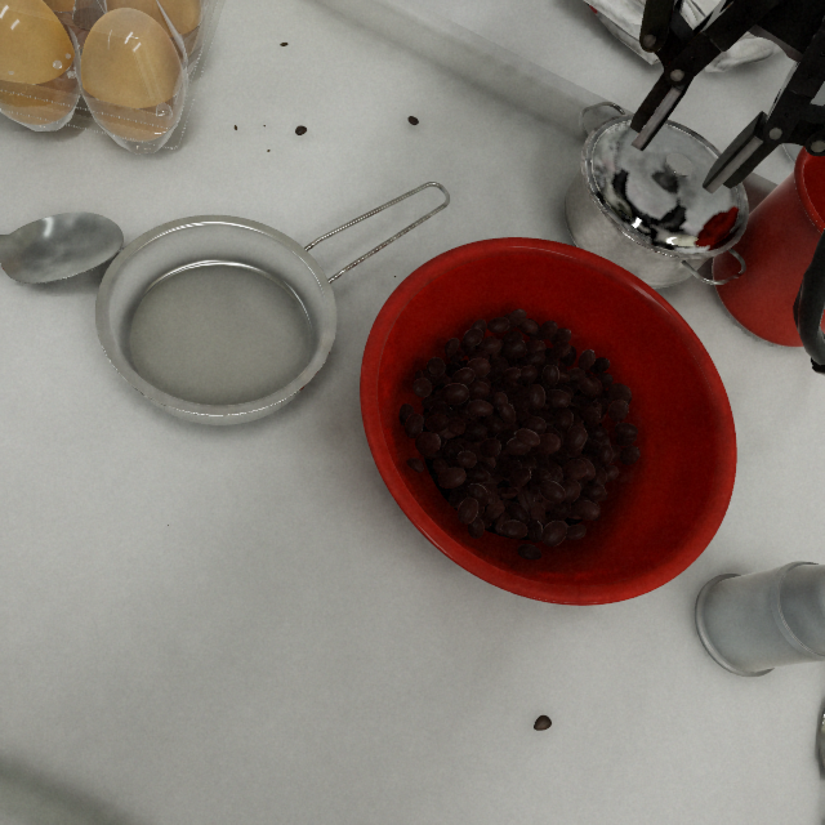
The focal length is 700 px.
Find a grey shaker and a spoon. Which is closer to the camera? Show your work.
Grey shaker: pixel (754, 612), depth: about 28.7 cm
Spoon: pixel (67, 240), depth: about 32.1 cm
Depths: 28.7 < 32.1
Closer: grey shaker
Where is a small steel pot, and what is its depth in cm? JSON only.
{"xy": [633, 257], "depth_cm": 37.0}
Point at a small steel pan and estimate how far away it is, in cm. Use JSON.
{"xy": [255, 295], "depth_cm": 33.7}
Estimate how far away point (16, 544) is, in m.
0.273
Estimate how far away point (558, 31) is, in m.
0.479
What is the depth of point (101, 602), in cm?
27.1
